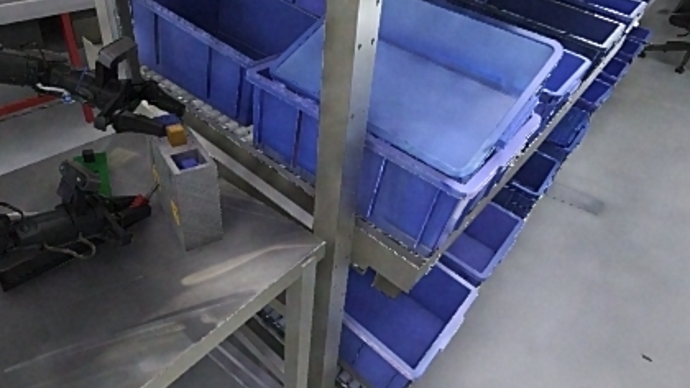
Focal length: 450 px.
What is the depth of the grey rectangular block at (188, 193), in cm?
74.3
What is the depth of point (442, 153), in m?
0.864
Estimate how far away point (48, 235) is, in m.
0.646
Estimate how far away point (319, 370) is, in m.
0.977
